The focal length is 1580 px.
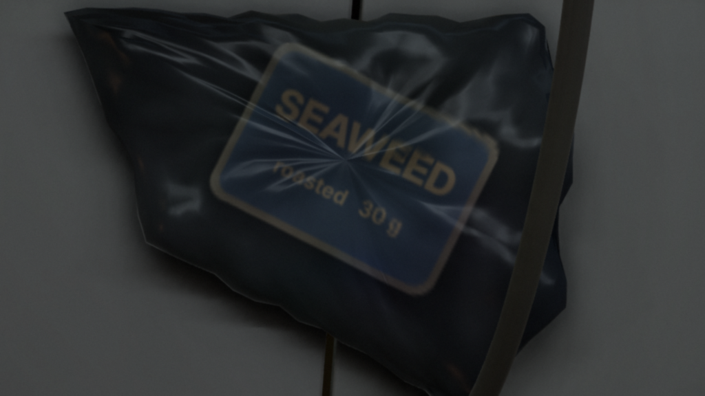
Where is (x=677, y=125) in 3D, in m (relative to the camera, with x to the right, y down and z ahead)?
(0.086, -0.019, 0.419)

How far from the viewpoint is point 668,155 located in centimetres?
41.8

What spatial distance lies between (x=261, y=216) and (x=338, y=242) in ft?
0.067

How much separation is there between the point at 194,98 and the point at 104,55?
0.026m

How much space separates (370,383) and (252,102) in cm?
7.9

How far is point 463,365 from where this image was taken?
15.45 inches

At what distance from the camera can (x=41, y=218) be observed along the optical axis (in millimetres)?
411

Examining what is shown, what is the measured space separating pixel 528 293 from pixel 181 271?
0.353 feet

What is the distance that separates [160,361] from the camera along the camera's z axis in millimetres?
408

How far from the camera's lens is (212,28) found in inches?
15.85

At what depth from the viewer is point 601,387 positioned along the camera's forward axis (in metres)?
0.411

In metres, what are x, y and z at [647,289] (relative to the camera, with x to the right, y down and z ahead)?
(0.077, 0.024, 0.414)

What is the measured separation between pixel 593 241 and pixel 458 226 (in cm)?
4.4

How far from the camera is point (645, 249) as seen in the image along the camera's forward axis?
16.35 inches

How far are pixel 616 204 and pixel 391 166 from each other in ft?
0.210

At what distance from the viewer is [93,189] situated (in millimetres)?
412

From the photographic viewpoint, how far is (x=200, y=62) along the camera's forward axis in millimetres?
398

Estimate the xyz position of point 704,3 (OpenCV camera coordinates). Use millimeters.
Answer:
(94, -52, 422)

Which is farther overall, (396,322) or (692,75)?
(692,75)
